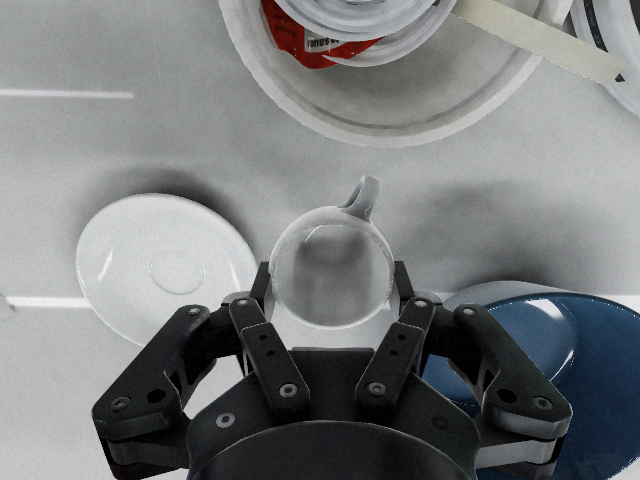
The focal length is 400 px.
Input: In order to align with the plastic lid near <284, 4>, should the arm translate left or right?
Output: From what I can see, left.
Input: Relative to the gripper, is the pale beige strip near <525, 33> on the left? (yes/no)
Output: No.
